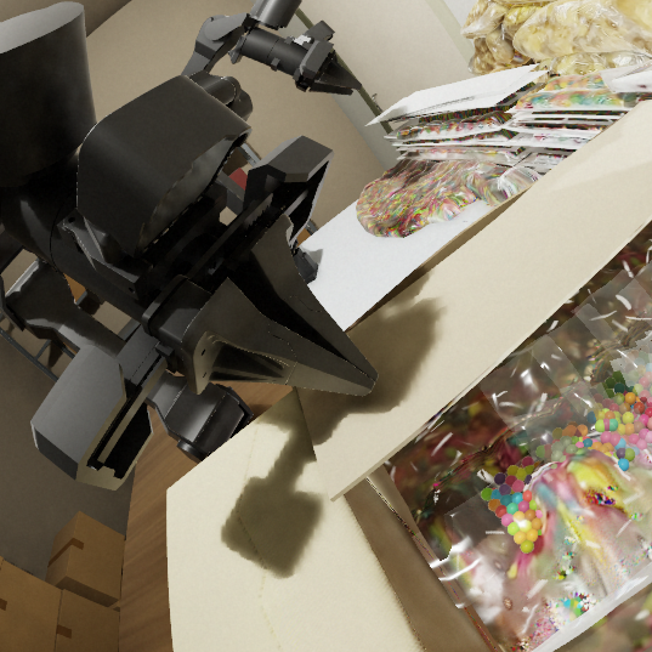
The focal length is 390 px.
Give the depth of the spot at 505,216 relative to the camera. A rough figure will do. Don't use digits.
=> twenty-four centimetres
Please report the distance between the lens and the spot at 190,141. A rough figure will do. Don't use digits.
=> ten centimetres
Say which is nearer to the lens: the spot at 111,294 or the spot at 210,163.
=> the spot at 210,163
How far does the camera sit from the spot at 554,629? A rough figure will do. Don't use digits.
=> thirteen centimetres
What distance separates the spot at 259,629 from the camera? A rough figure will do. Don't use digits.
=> thirteen centimetres
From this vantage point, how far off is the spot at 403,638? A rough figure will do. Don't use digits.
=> ten centimetres
